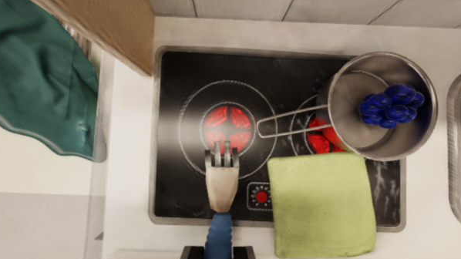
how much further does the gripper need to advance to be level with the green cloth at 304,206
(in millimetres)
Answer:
40
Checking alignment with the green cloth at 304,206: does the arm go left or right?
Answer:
right
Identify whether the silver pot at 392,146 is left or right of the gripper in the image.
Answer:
right
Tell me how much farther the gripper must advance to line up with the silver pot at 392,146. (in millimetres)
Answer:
32
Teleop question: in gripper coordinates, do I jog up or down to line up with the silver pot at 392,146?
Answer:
up
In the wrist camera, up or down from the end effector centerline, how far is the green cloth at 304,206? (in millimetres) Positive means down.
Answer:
-17
